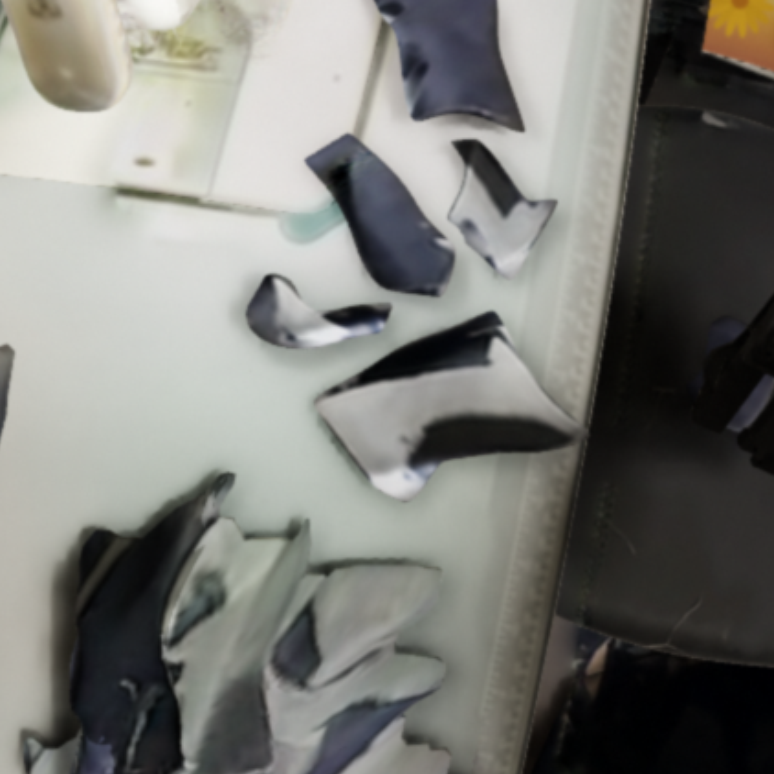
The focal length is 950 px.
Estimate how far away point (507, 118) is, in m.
0.362
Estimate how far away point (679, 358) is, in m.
0.679
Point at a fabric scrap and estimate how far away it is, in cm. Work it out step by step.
Pixel: (428, 422)
Edge pixels: (344, 450), (533, 377)
Span in the image = sqrt((533 - 344)^2 + (450 - 377)^2) = 203 px
Real span ≈ 7.6 cm
Distance = focal length * real span / span in the image = 950 * 7.6 / 203 = 35.6 cm
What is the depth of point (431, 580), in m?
0.341
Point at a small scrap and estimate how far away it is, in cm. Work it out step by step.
Pixel: (268, 318)
Edge pixels: (249, 302), (370, 334)
Span in the image = sqrt((370 - 249)^2 + (334 - 302)^2) = 125 px
Real span ≈ 4.7 cm
Distance = focal length * real span / span in the image = 950 * 4.7 / 125 = 35.7 cm
